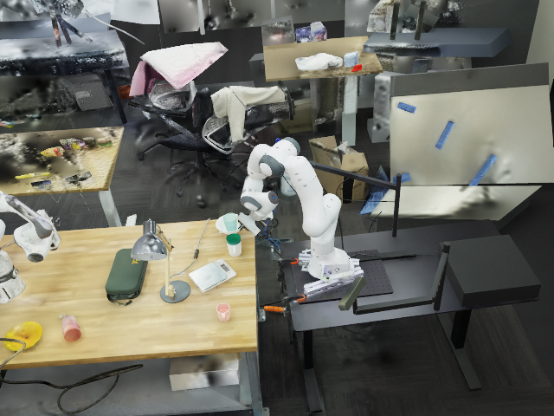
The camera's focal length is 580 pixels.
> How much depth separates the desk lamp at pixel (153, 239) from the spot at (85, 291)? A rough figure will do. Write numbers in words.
forty-six centimetres
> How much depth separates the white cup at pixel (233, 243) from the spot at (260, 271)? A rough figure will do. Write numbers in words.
ninety-nine centimetres
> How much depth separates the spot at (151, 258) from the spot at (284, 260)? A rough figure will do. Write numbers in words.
thirty-nine centimetres
